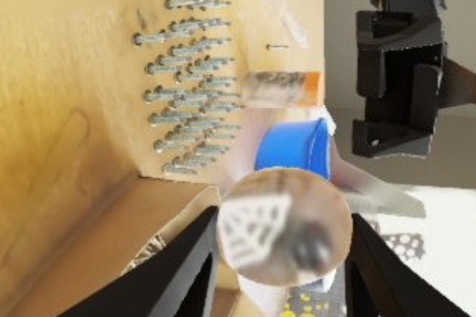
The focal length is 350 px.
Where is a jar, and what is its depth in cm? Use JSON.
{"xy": [269, 90], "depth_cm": 52.1}
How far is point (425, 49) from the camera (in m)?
0.259
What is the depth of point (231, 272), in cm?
34.4
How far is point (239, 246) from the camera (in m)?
0.104
